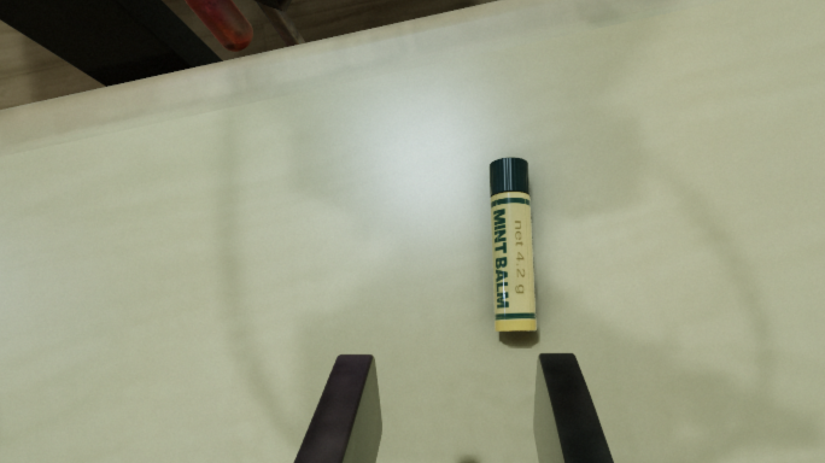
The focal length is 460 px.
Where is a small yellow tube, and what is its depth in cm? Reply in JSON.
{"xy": [515, 217], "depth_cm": 17.5}
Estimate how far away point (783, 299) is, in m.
0.18
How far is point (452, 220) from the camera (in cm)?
19.3
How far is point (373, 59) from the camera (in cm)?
20.5
